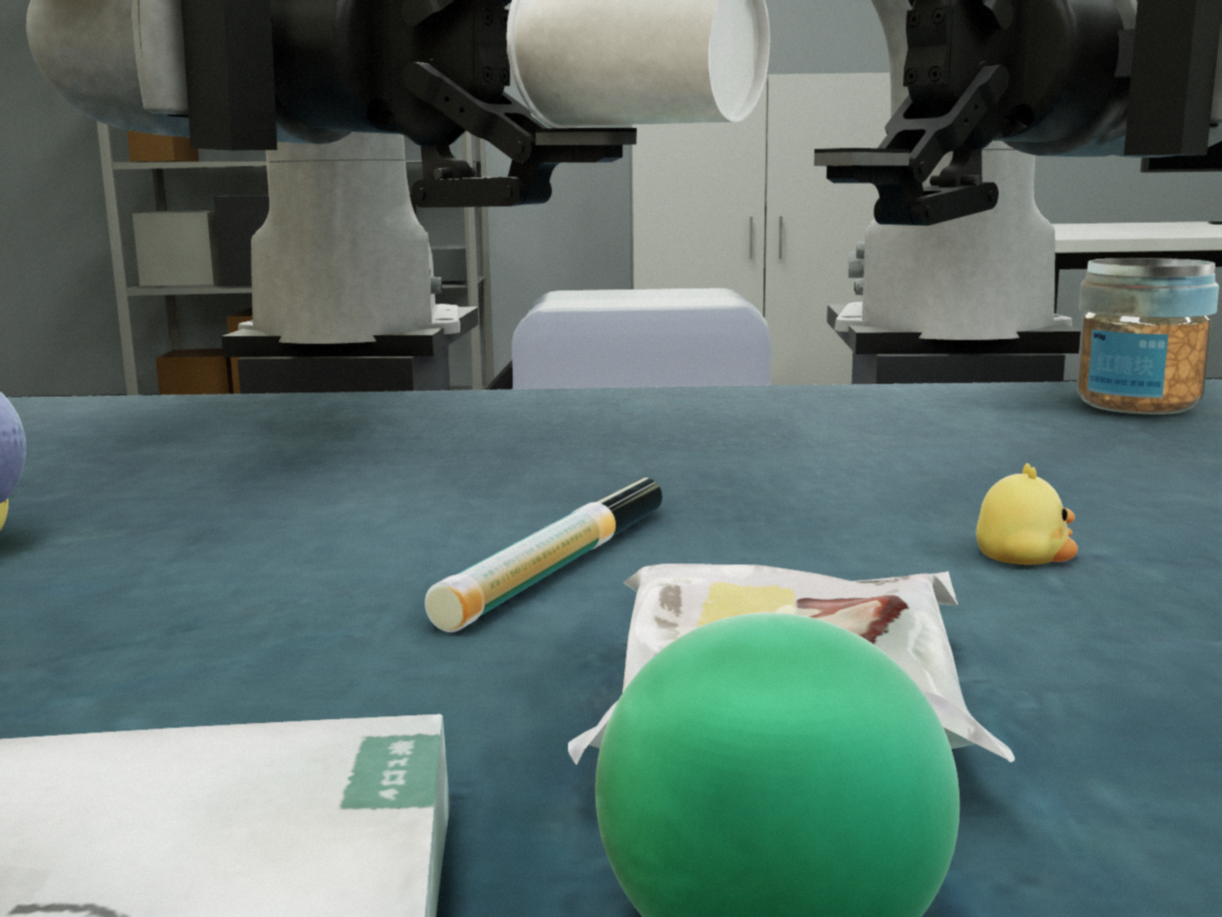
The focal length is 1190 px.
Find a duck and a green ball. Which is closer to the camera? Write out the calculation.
Duck: at (1030, 524), depth ≈ 41.0 cm
Green ball: at (715, 762), depth ≈ 18.3 cm
Depths: 18.3 < 41.0
Answer: green ball
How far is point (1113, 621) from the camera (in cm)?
36.4
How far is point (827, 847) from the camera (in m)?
0.178
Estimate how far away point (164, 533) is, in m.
0.470
